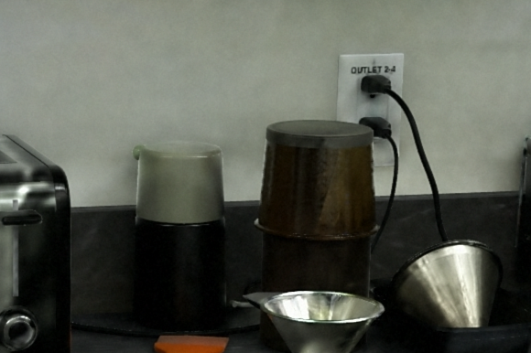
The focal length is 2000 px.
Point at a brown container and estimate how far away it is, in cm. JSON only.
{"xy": [316, 188], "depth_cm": 180.8}
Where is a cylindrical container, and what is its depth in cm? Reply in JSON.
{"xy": [165, 207], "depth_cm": 190.3}
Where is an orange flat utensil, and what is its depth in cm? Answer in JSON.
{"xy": [189, 350], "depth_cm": 184.3}
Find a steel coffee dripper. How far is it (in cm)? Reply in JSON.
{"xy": [323, 336], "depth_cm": 165.9}
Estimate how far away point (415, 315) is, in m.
1.870
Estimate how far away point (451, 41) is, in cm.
204.7
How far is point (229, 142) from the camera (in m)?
2.011
